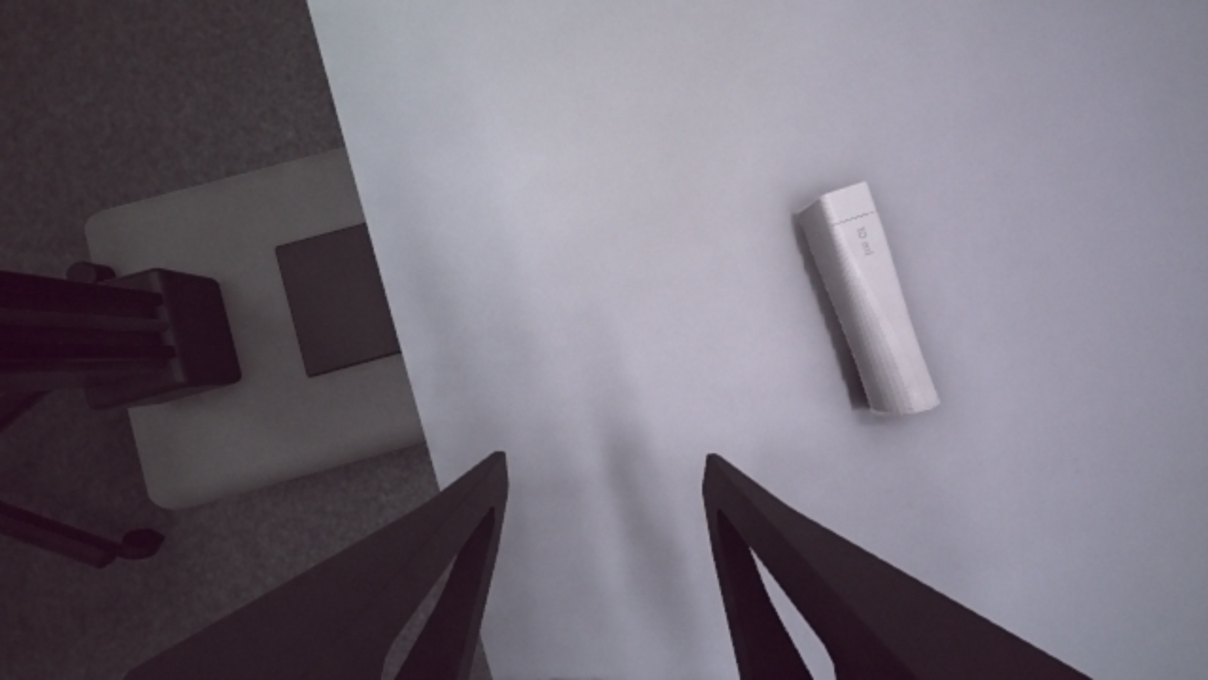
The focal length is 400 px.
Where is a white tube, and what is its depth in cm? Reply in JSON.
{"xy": [878, 299], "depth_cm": 14.9}
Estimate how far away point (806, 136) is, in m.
0.172
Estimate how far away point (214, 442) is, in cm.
58.3
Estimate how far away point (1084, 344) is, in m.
0.170
